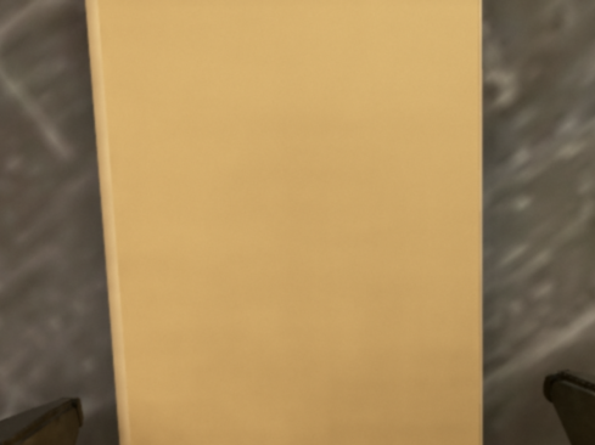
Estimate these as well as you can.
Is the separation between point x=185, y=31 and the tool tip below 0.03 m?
No.
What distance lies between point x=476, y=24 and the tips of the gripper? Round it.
Roughly 7 cm.
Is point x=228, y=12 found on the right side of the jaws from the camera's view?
No.
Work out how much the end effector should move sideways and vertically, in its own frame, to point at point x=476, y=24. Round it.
Right by 2 cm, then up by 6 cm.
